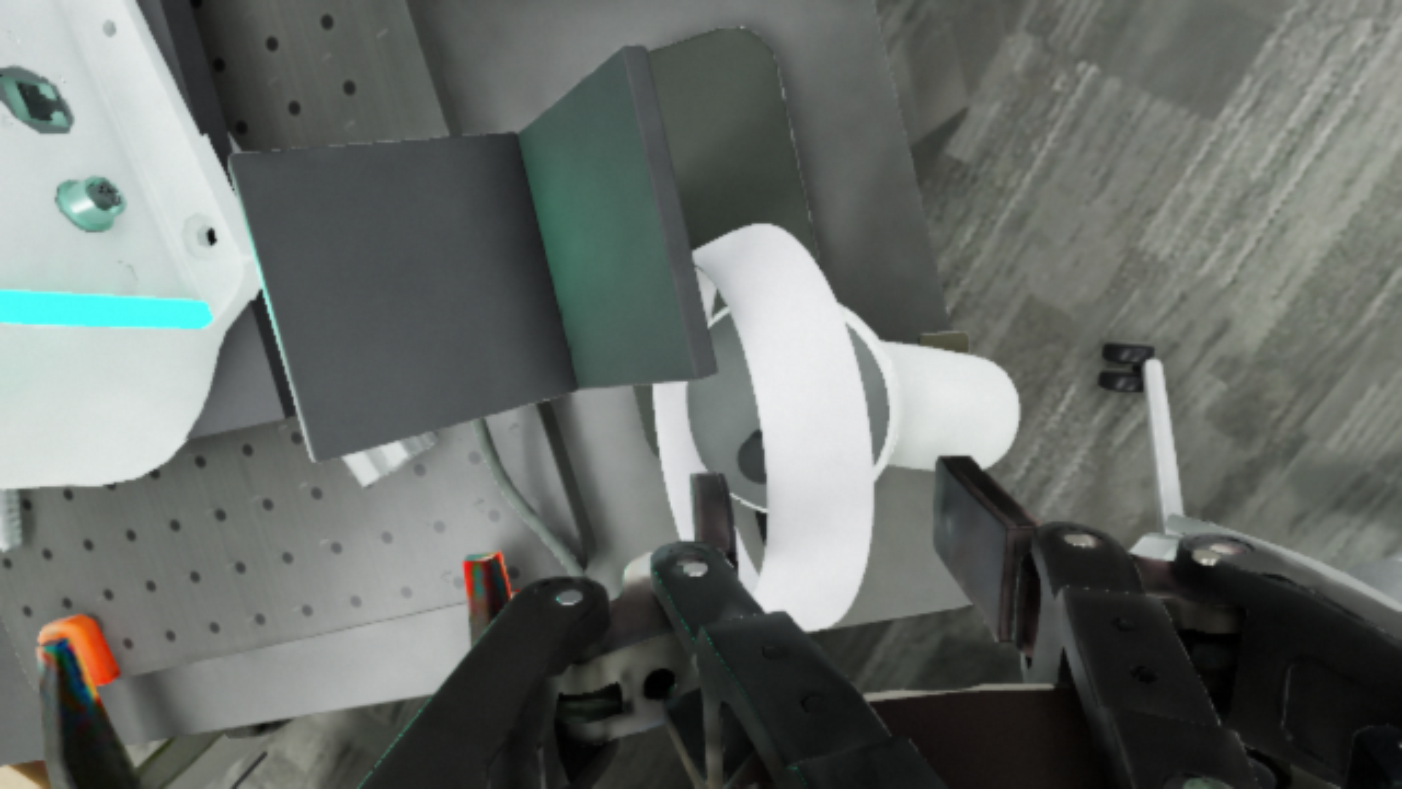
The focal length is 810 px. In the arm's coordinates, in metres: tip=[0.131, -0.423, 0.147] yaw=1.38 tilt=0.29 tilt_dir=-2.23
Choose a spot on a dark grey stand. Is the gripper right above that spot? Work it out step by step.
Dark grey stand: at (399, 349)
Going straight down, the gripper lands at: (835, 440)
Gap right in the image ≈ -0.088 m
Gap up in the image ≈ 0.037 m
Image right, in the arm's axes = (cos(yaw), sin(yaw)) = (cos(1.38), sin(1.38)) = (0.190, 0.982)
Image up, in the arm's axes = (-sin(yaw), cos(yaw)) = (-0.982, 0.190)
Move = gap right * image right + gap up * image up = -0.088 * (0.190, 0.982) + 0.037 * (-0.982, 0.190) = (-0.053, -0.079) m
New position = tip + move = (0.131, -0.423) + (-0.053, -0.079) = (0.078, -0.502) m
Distance to move = sqrt((-0.053)^2 + (-0.079)^2) = 0.095 m
Lined up (within 0.02 m)? 0.095 >= 0.02, so no
